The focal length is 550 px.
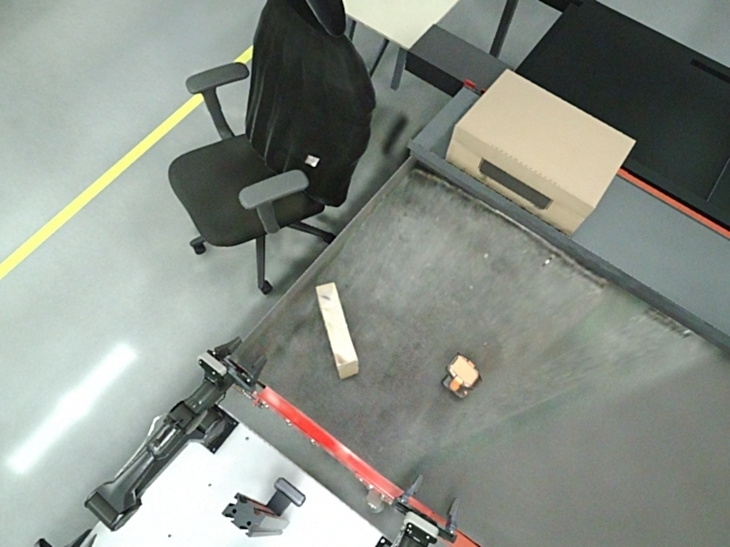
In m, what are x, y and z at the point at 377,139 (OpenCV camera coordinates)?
(0.068, -0.716, 2.902)

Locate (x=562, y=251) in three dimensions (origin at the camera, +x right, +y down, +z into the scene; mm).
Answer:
(638, -72, 1764)

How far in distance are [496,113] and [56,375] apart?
203.9cm

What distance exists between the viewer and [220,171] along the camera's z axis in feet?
7.419

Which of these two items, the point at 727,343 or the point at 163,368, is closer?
the point at 727,343

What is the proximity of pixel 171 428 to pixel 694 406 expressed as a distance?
1.434m

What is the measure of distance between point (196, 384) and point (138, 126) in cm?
142.7

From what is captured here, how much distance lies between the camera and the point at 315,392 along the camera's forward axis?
5.027ft

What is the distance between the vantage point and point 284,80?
189.4cm

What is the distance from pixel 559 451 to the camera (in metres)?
1.502

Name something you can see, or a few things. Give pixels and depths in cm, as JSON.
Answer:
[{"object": "black office chair", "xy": [274, 167], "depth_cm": 217.2}, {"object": "brown cardboard package", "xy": [345, 367], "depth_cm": 145.5}, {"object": "big carton", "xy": [512, 147], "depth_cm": 164.7}]

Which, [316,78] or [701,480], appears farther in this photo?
[316,78]

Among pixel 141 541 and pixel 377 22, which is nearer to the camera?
pixel 141 541

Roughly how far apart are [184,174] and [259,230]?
0.412 m

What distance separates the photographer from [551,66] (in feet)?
7.032

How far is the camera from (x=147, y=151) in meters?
2.790

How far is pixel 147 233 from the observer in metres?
2.599

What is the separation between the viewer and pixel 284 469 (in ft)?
4.883
